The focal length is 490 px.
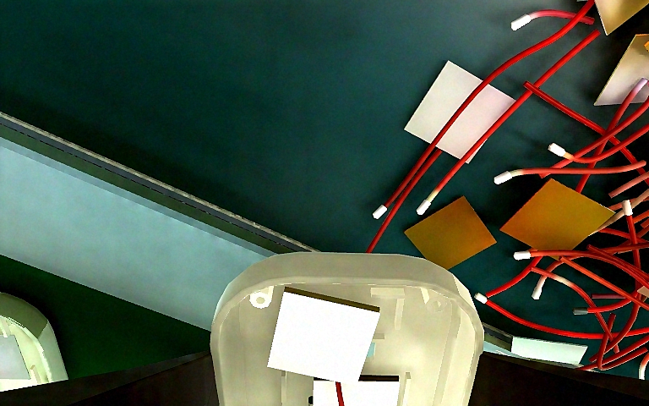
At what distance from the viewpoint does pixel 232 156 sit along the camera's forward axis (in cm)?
13.9

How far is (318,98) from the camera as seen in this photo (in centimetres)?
13.0

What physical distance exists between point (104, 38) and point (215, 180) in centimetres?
4.7

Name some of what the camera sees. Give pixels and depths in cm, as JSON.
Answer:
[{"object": "white square block", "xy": [297, 348], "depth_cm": 10.5}]

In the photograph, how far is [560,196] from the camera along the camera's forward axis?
130mm

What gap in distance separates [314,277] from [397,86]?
0.205ft

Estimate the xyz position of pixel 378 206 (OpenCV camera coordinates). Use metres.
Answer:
(0.016, 0.001, 0.147)

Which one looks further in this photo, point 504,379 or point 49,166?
point 49,166

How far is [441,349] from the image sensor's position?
0.11 meters

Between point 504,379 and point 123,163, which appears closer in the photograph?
point 504,379

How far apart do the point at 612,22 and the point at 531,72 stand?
2.1cm

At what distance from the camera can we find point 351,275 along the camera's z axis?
0.09 m

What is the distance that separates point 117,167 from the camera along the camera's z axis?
139 millimetres

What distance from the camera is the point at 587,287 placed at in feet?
0.53

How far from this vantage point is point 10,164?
0.13 m

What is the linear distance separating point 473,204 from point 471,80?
39 mm

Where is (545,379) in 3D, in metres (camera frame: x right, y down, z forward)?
(0.033, 0.027, 0.073)

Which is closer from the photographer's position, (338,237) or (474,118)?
(474,118)
